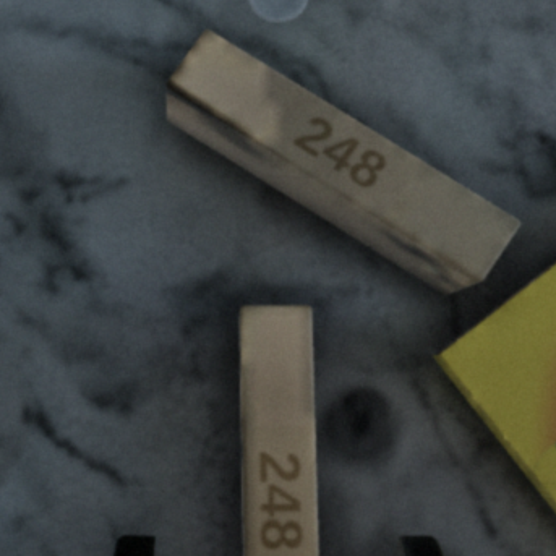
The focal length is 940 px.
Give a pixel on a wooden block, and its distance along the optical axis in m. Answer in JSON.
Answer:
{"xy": [265, 470], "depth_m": 0.182}

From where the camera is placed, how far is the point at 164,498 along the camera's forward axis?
0.674ft

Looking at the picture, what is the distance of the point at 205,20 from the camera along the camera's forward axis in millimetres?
219

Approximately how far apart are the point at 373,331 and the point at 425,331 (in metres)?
0.011

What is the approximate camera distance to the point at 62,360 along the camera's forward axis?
20.8 cm

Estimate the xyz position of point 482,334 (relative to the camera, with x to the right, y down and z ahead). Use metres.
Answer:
(0.043, 0.012, 0.204)

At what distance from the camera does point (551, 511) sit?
209mm

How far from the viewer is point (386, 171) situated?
7.49 inches

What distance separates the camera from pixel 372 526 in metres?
0.207

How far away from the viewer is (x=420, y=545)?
164 mm

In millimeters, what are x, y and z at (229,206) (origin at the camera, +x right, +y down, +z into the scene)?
(-11, -16, 214)

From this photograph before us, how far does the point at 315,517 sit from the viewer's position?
0.181 m
